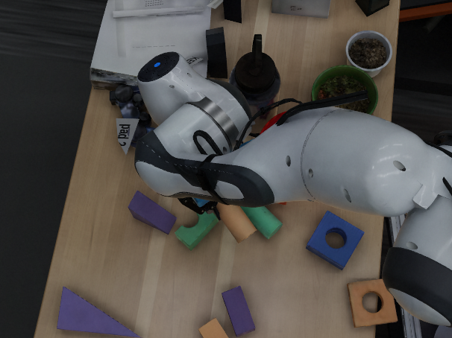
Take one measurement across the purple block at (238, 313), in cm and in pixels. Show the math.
Physical size: about 7.9 cm
Endpoints: (230, 289), (246, 333)
Size in the image = sqrt((246 - 230)^2 + (333 - 289)^2) = 47 px
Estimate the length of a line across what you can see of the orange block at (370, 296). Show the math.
Physical size: about 7.5 cm
Endpoints: (368, 280), (375, 324)
Size in the image = sqrt((375 - 368)^2 + (324 - 280)^2) = 45 px
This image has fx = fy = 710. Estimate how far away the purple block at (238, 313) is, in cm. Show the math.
Distance = focal length * physical size / size in the image = 710 * 7.9 / 47 = 119.3 cm
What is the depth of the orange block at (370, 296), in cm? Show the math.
Distance = focal length * physical size / size in the image = 710 * 7.5 / 45 = 118.3 cm
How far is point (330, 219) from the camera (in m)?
1.28
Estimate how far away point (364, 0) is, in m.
1.44
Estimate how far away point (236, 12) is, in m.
1.45
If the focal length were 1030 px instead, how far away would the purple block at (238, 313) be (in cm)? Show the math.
Distance = focal length * physical size / size in the image = 1030 * 7.9 / 47 = 173.1 cm
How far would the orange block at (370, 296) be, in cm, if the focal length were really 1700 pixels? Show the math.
Distance = focal length * physical size / size in the image = 1700 * 7.5 / 45 = 283.3 cm
